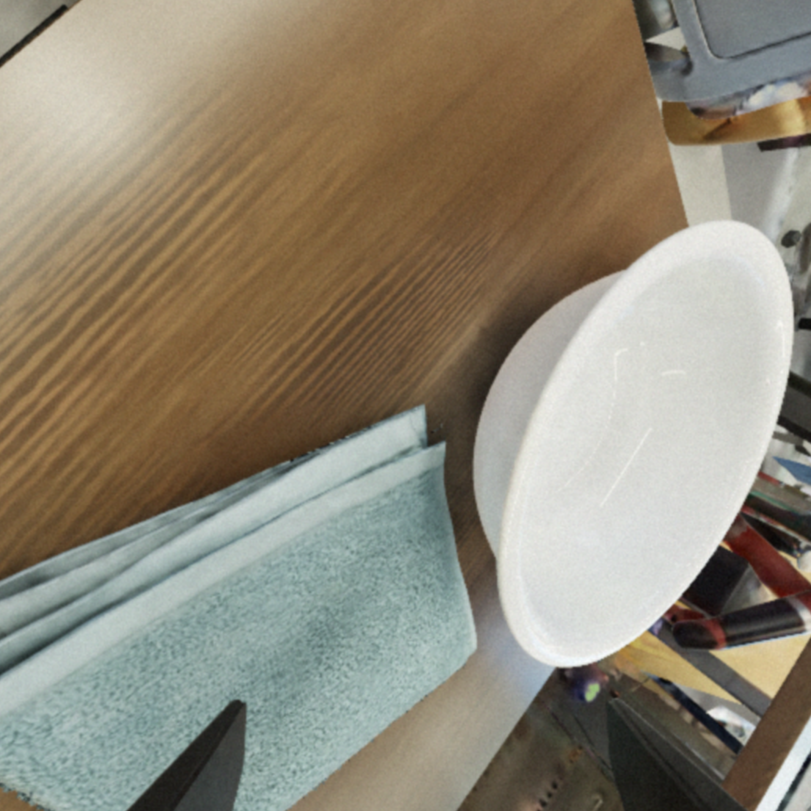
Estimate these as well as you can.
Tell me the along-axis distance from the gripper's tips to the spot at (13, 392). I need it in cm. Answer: 3.1 cm
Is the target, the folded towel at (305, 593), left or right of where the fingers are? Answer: left
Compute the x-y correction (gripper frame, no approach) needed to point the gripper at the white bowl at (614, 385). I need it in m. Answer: 0.128 m to the right / 0.092 m up
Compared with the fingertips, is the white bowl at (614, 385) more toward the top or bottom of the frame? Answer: top
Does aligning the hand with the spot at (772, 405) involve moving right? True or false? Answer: true
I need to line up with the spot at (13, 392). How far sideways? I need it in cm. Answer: 11.7 cm to the left
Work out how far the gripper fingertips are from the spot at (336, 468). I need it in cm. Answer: 9.1 cm
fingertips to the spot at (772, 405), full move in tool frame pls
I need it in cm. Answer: 20.0 cm to the right / 7.6 cm up / 14.2 cm forward
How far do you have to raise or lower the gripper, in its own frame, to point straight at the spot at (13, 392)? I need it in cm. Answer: 6.9 cm up
